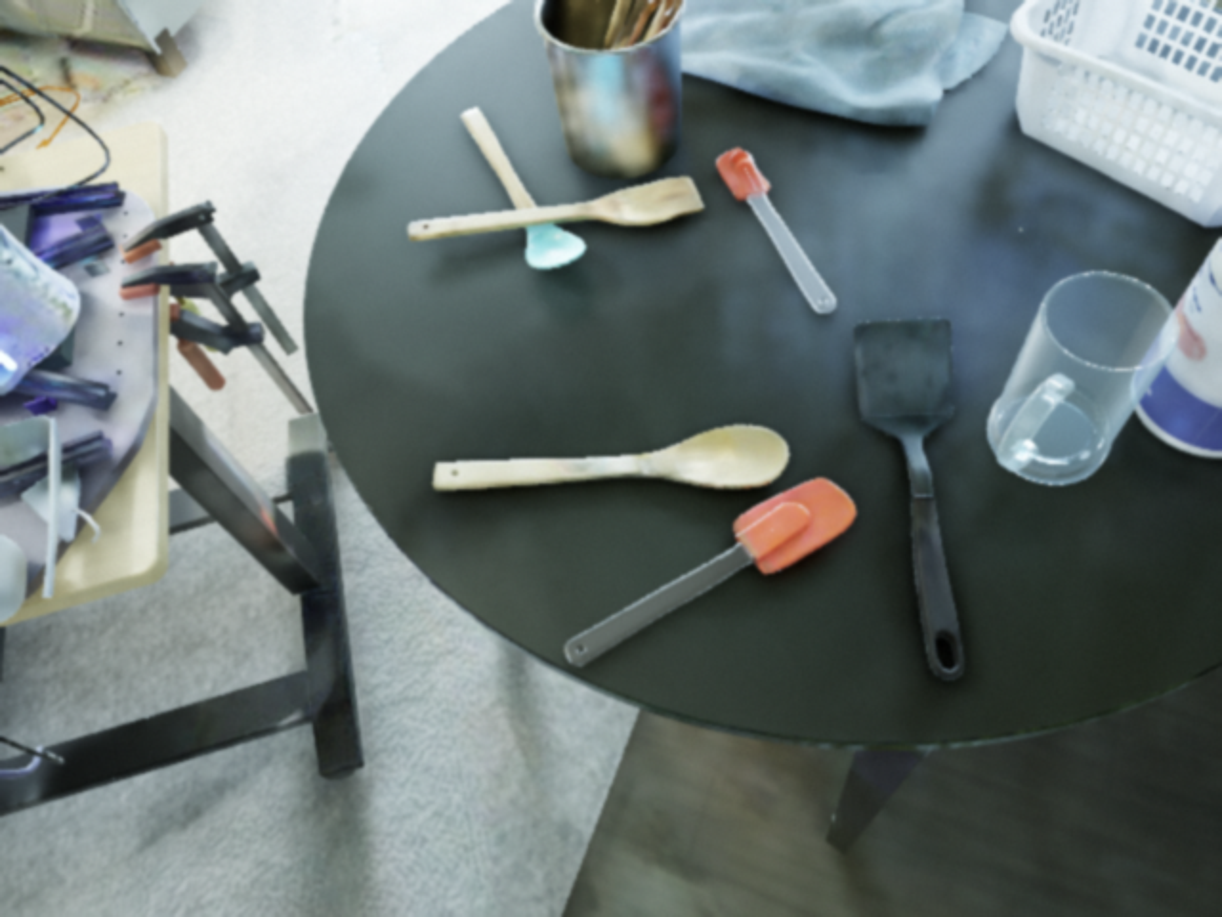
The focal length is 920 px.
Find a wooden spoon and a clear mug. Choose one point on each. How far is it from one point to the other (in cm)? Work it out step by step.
Wooden spoon: at (726, 451), depth ~ 78.5 cm
Clear mug: at (1110, 346), depth ~ 71.1 cm
Difference across the image ~ 29.8 cm
Depth difference = 78.5 - 71.1 = 7.4 cm
Total distance = sqrt(difference across the image**2 + depth difference**2) = sqrt(29.8**2 + 7.4**2) = 30.7 cm
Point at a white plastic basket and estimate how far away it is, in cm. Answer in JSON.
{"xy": [1070, 92], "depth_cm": 96.8}
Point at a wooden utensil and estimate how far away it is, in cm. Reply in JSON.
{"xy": [663, 193], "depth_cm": 95.0}
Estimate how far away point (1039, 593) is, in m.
0.70
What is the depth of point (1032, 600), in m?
0.69
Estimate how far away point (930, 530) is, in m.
0.71
